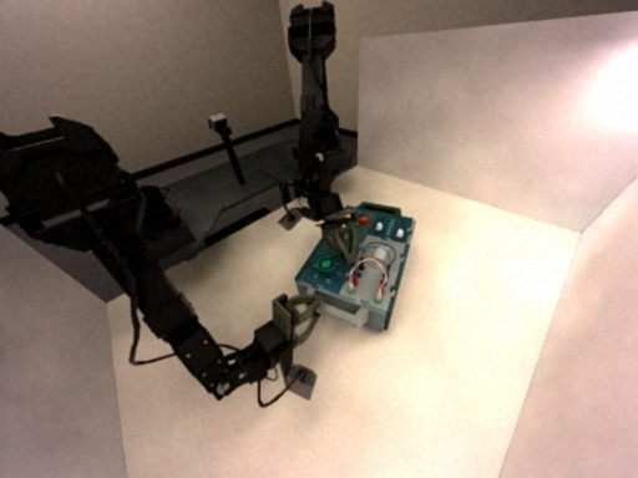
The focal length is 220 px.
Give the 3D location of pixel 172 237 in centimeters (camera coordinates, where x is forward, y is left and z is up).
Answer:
(53.9, 36.3, 0.5)

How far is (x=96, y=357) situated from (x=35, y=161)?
420 millimetres

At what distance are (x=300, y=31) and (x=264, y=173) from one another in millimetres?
482

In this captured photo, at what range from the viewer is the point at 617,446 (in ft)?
0.62

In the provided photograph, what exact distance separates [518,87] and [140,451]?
1.11 metres

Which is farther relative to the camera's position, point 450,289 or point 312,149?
point 450,289

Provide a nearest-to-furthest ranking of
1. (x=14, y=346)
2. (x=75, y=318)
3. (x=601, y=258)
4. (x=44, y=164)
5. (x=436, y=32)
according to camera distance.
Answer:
(x=44, y=164) < (x=14, y=346) < (x=601, y=258) < (x=75, y=318) < (x=436, y=32)

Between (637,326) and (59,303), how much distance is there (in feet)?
2.94

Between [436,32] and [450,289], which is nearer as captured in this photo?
[450,289]

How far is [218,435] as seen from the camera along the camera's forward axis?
0.37 meters

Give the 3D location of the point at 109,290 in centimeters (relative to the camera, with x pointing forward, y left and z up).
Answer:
(159.8, 154.2, -38.0)

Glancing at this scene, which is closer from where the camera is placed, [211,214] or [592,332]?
[592,332]

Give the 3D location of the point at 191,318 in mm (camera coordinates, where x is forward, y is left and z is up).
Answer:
(291, 171, -106)

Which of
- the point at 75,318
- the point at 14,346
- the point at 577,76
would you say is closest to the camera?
the point at 14,346

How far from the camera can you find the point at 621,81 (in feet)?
1.48

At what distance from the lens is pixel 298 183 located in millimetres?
1095

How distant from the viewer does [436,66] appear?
0.65 meters

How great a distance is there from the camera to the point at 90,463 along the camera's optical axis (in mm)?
305

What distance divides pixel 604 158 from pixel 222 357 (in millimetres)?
921

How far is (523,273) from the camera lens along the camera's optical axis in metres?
0.55

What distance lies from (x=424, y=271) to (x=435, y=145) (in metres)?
0.48

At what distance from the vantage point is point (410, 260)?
0.61m

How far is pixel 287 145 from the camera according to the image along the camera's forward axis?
1.09 meters
